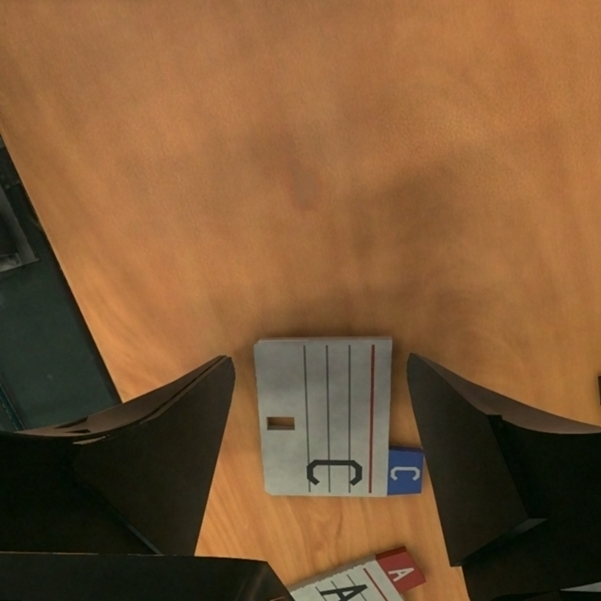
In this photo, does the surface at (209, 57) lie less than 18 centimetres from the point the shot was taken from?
yes

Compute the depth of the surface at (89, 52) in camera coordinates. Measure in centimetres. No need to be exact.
13 centimetres

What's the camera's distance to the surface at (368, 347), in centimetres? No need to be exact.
15 centimetres

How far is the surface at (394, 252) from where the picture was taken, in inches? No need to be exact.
6 inches

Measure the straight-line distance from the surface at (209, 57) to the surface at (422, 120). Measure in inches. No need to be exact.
3 inches

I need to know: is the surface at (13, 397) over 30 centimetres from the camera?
no

